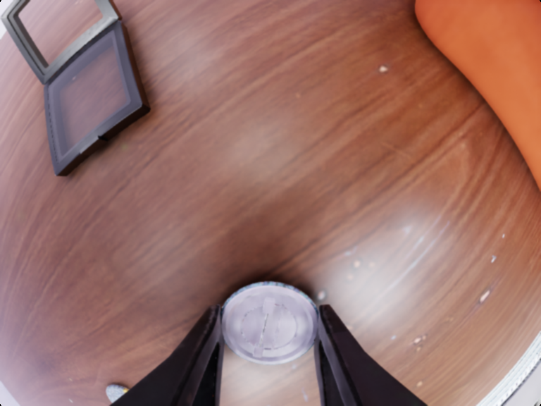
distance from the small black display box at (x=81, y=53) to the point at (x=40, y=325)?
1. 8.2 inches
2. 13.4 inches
1
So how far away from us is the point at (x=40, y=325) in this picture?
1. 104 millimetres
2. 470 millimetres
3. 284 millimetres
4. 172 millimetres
1
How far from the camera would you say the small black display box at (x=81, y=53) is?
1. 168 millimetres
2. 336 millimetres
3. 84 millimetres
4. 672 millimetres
3
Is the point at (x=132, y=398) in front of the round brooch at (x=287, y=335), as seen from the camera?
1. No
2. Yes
2
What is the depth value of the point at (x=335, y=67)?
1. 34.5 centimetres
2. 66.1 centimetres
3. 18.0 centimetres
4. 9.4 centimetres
4
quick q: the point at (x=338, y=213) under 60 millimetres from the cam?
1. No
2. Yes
1
